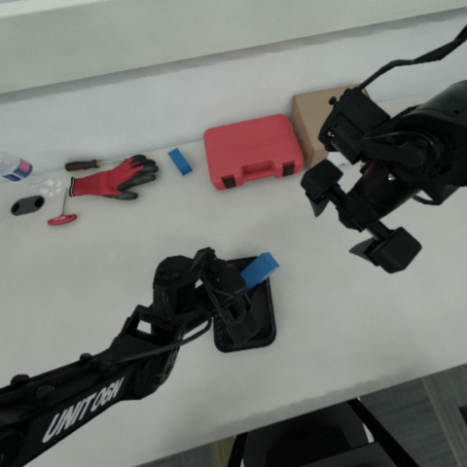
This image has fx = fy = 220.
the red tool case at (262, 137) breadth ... 28.2 cm
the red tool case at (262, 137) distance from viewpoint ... 70.3 cm
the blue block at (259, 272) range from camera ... 47.0 cm
